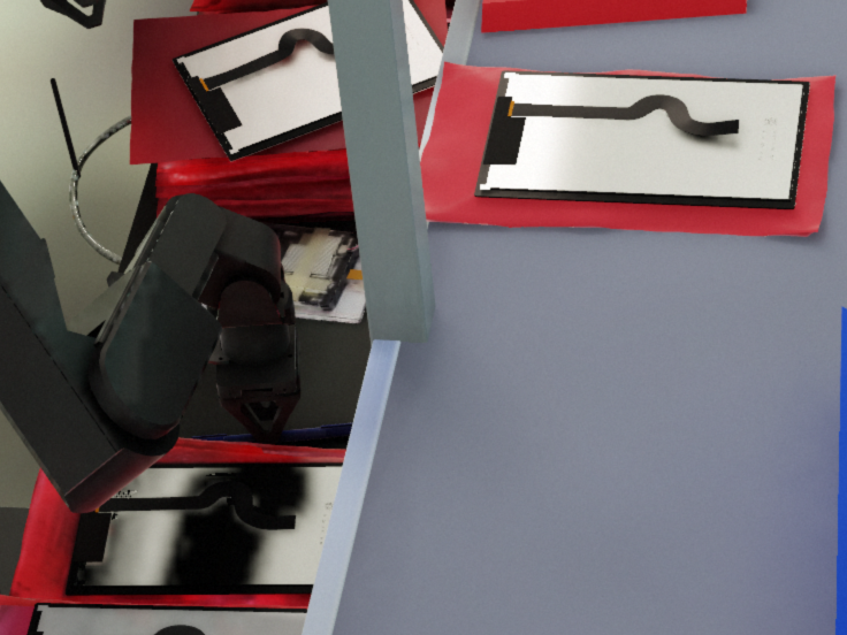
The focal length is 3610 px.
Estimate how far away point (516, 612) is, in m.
2.281
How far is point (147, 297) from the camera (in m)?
2.738
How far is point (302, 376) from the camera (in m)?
3.132
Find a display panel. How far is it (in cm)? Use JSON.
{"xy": [241, 93], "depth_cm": 329.1}
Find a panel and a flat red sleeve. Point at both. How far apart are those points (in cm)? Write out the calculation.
Panel: at (693, 162), depth ~ 257.7 cm
Flat red sleeve: at (466, 111), depth ~ 264.4 cm
Offset in the image plane ~ 16.9 cm
Depth offset = 264.4 - 257.7 = 6.7 cm
Straight-line distance = sqrt(offset in the image plane**2 + depth offset**2) = sqrt(16.9**2 + 6.7**2) = 18.2 cm
